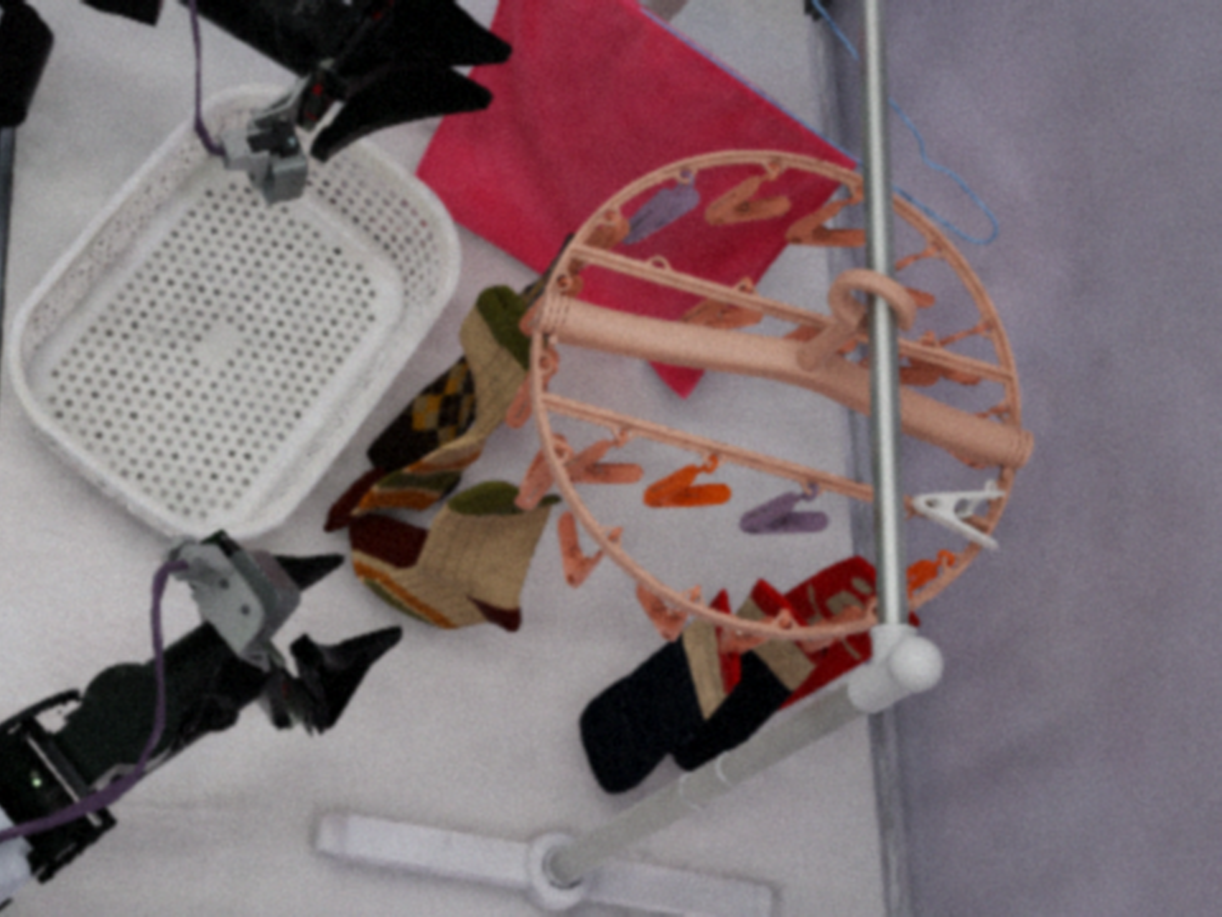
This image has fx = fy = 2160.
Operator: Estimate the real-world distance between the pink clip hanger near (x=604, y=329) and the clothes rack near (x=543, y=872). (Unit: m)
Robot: Around 0.44 meters.
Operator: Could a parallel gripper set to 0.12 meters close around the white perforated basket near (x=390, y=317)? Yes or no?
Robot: no
